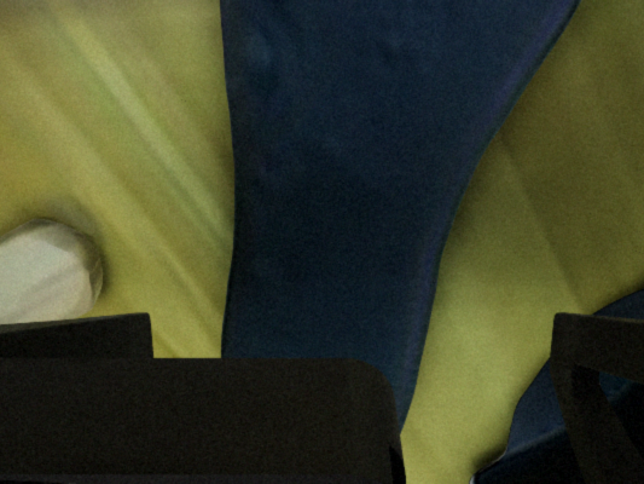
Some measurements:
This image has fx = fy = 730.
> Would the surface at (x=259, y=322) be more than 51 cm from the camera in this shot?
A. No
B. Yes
A.
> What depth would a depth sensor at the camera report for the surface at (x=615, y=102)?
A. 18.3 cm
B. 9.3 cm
A.
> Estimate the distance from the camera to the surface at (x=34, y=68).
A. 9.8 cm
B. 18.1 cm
B.
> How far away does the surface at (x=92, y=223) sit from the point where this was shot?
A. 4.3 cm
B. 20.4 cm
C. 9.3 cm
B.
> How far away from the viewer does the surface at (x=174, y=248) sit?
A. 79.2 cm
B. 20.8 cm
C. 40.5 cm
B.
